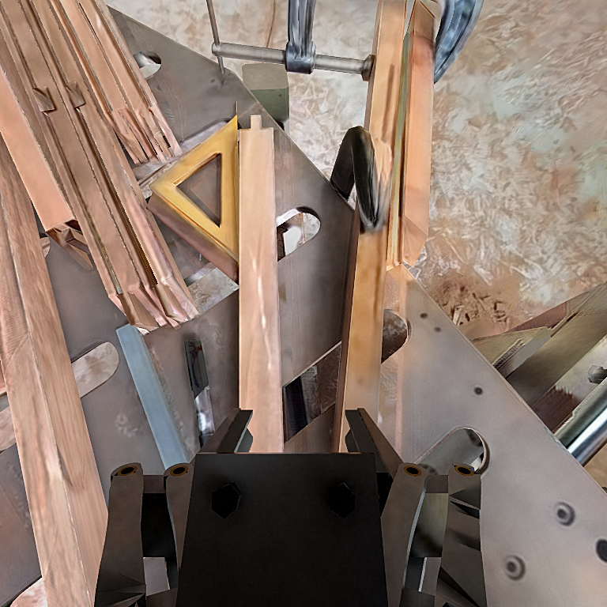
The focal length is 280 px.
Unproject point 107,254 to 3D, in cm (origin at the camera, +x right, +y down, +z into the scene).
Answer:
(-17.9, -4.5, 25.5)

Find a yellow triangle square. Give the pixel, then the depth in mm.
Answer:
(218, 144), 317 mm

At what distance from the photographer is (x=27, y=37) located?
0.310 m

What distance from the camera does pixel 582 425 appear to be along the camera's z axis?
33.7 centimetres

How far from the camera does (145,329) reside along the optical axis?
0.271 metres

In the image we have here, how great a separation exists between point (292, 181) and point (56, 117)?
25.0cm

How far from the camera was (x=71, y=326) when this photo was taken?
0.902 feet

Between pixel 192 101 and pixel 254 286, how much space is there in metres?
0.262

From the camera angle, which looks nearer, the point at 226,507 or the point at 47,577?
the point at 226,507

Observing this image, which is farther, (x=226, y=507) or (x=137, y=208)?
(x=137, y=208)

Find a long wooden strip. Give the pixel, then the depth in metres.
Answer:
(48, 104), 0.312 metres

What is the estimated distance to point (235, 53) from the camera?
0.317 metres

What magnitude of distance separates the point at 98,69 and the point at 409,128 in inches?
13.21

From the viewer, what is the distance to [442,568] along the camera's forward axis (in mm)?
64

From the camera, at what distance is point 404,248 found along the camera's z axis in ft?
0.934

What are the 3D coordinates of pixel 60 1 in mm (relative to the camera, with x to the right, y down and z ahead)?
(-280, -349, 321)

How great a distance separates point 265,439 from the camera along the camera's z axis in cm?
22.7

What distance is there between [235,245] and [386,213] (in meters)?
0.151

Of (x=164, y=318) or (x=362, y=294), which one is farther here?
(x=164, y=318)

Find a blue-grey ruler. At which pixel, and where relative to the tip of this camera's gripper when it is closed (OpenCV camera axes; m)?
[164,432], offset (-0.124, 0.043, 0.078)

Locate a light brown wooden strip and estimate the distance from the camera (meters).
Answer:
[255,300], 0.253 meters

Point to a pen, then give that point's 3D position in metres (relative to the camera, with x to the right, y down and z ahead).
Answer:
[203, 394], at (-0.091, 0.083, 0.253)
